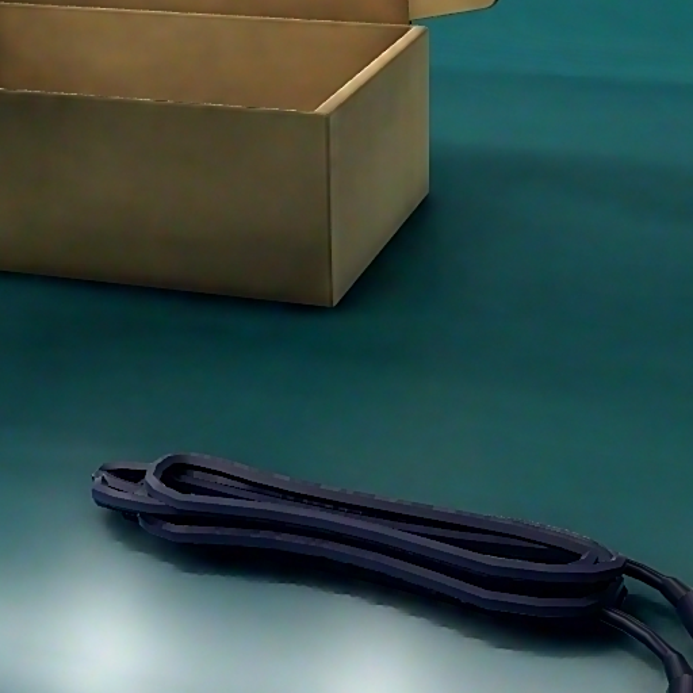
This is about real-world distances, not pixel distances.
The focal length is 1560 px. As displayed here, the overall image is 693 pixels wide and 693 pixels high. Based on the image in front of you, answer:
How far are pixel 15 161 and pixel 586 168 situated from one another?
0.200 metres

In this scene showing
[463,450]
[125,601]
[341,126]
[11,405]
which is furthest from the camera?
[341,126]

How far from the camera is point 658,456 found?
351 millimetres

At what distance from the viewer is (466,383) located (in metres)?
0.386

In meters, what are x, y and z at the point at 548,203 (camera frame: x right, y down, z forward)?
(0.065, -0.046, 0.504)

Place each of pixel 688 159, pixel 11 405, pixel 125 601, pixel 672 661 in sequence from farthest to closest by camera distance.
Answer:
pixel 688 159
pixel 11 405
pixel 125 601
pixel 672 661

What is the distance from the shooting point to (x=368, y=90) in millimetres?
437

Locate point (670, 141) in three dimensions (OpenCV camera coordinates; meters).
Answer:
(0.117, -0.074, 0.561)

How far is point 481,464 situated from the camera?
349 mm

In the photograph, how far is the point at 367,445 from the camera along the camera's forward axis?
1.175 feet

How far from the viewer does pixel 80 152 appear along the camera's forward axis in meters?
0.434

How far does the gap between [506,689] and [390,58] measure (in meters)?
0.232

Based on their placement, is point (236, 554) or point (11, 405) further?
point (11, 405)

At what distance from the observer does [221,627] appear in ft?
0.967

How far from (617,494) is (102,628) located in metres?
0.114

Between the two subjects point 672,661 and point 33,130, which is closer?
point 672,661

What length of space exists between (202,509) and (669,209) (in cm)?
24.3

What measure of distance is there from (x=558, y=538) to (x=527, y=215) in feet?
0.708

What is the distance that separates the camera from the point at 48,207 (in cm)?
44.4

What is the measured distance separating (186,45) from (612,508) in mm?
256

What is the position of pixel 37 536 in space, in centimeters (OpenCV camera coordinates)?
(-6.4, 4.0, 32.5)

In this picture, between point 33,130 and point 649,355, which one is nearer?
point 649,355

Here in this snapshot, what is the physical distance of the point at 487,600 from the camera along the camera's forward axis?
11.15 inches
